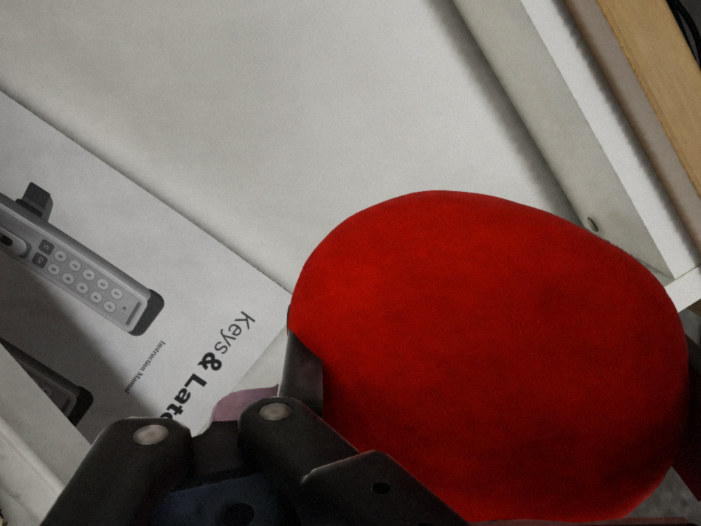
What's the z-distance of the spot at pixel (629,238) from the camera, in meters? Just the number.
0.319
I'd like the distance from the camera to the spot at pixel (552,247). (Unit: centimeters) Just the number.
13.3
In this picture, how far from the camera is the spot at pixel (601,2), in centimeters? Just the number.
23.5
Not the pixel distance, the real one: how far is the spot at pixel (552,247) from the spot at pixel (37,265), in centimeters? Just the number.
29.8
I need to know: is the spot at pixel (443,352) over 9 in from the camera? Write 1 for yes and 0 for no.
0
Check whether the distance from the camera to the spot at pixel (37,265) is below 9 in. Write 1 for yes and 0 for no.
0
